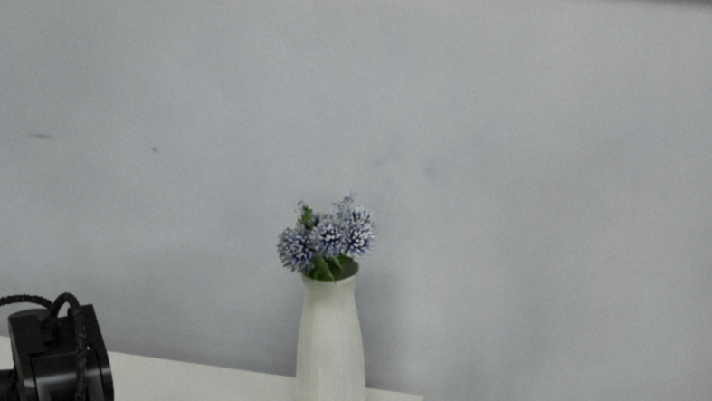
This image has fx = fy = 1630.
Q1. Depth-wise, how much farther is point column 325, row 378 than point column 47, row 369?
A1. Roughly 1.6 feet.

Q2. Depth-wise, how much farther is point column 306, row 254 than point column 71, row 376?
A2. Roughly 1.3 feet.

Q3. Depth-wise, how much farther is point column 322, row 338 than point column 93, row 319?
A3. Roughly 1.3 feet.

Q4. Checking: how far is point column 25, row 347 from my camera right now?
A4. Roughly 5.6 feet.

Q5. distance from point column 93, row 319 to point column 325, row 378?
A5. Roughly 1.6 feet.

